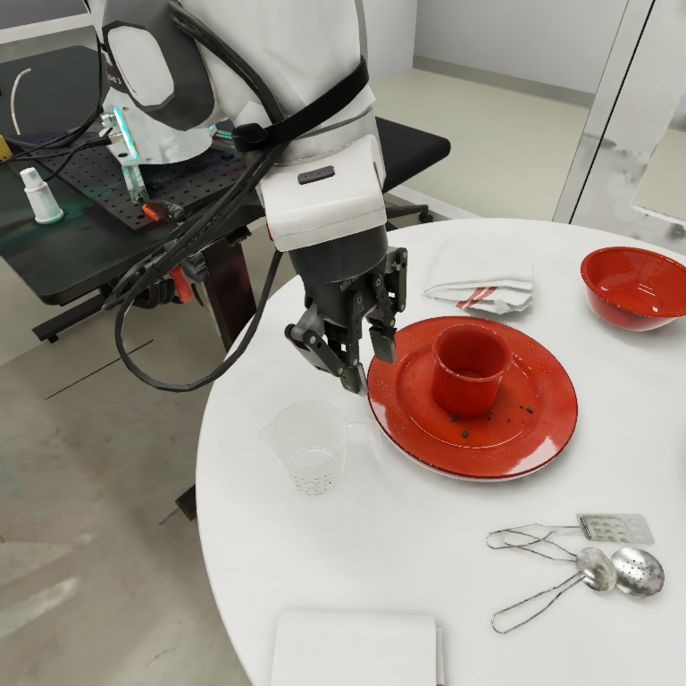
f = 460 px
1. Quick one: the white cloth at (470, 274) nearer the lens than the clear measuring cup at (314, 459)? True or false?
false
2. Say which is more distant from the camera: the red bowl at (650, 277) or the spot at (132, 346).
the spot at (132, 346)
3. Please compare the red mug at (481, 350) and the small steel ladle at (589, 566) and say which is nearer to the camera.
the small steel ladle
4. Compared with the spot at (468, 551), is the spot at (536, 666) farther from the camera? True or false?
false
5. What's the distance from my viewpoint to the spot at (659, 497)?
50.7 centimetres
